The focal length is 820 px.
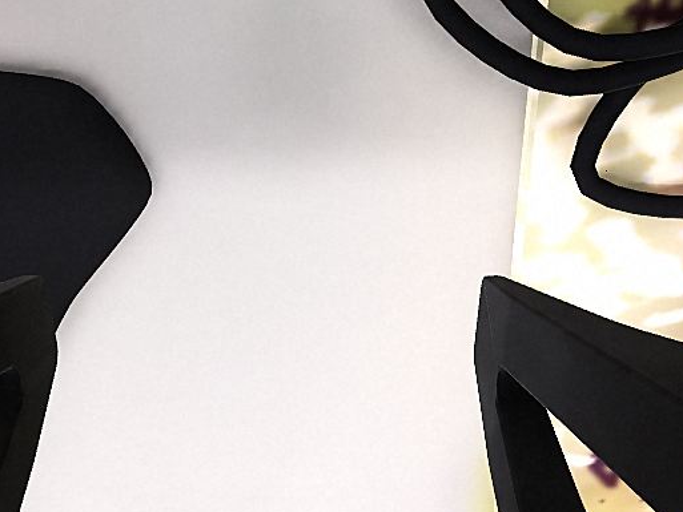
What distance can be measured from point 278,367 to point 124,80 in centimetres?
8.5

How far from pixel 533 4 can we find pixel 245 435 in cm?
13.7

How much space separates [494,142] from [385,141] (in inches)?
0.96

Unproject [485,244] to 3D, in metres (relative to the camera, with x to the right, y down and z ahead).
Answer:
(0.034, -0.003, 0.198)

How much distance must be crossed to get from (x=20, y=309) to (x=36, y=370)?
0.011 metres

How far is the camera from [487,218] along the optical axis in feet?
0.639

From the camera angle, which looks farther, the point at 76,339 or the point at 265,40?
the point at 76,339

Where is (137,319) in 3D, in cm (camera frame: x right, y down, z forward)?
(-5.2, 1.6, 20.7)

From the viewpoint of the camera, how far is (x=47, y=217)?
7.34 inches

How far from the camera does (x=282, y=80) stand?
175 mm

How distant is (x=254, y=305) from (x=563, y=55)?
93 millimetres

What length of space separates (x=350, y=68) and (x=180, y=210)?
52 mm

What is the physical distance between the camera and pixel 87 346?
211mm

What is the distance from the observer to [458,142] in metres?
0.184

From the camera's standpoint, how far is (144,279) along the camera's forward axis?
201mm

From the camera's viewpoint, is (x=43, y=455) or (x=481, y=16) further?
(x=43, y=455)

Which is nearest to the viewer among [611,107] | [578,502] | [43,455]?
[578,502]

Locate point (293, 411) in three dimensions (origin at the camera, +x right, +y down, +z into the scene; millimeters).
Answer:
(-13, 43, 225)

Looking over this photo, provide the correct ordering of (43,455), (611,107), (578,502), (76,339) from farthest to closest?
(43,455) → (76,339) → (611,107) → (578,502)

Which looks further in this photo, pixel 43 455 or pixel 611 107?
pixel 43 455

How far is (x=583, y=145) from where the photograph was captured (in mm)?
172

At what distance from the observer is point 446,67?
0.175 meters

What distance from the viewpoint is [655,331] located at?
0.678ft
